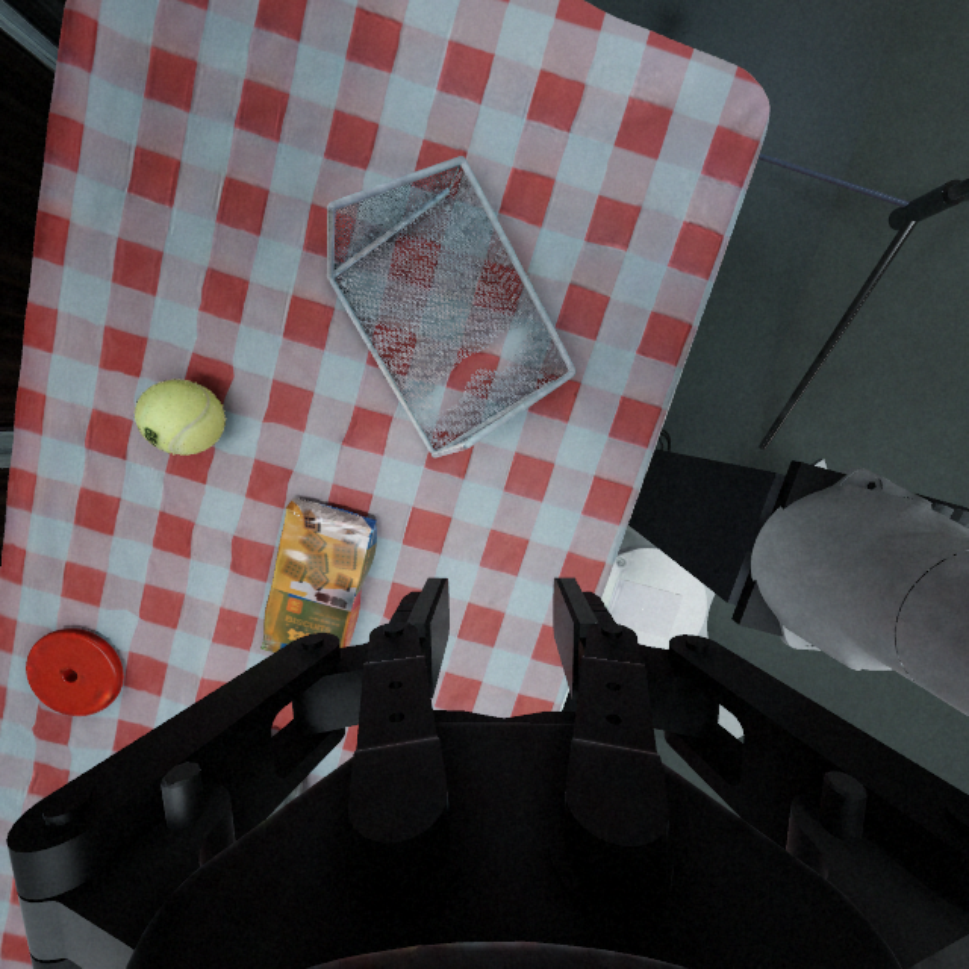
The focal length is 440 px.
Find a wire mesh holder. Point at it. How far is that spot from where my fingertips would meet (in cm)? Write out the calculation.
Where the fingertips would meet: at (501, 611), depth ≈ 15.0 cm
Wire mesh holder: at (427, 206), depth ≈ 39.2 cm
Forward = object depth − fingertip depth = 39.2 − 15.0 = 24.2 cm
Right of the fingertips ≈ -5.6 cm
Down from the fingertips ≈ -28.9 cm
Straight-line distance = √(forward² + right² + down²) = √(24.2² + (-5.6)² + (-28.9)²) = 38.1 cm
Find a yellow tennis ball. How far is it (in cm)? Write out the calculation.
Pixel: (164, 409)
Edge pixels: (152, 445), (207, 389)
Size in pixels = √((207 − 152)² + (445 − 389)²) = 78 px
True size ≈ 6.4 cm
Distance from the camera = focal length × true size / size in pixels = 440 × 6.4 / 78 = 36.1 cm
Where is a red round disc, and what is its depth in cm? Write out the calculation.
Pixel: (93, 691)
Edge pixels: (26, 672), (123, 672)
Size in pixels = 123 − 26 = 97 px
True size ≈ 9.8 cm
Distance from the camera = focal length × true size / size in pixels = 440 × 9.8 / 97 = 44.5 cm
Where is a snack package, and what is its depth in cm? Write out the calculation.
Pixel: (309, 565)
Edge pixels: (274, 572), (361, 591)
Size in pixels = √((361 − 274)² + (591 − 572)²) = 89 px
True size ≈ 8.6 cm
Distance from the camera = focal length × true size / size in pixels = 440 × 8.6 / 89 = 42.5 cm
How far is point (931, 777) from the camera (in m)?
0.065
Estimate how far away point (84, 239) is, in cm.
40.1
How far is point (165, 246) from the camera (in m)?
0.406
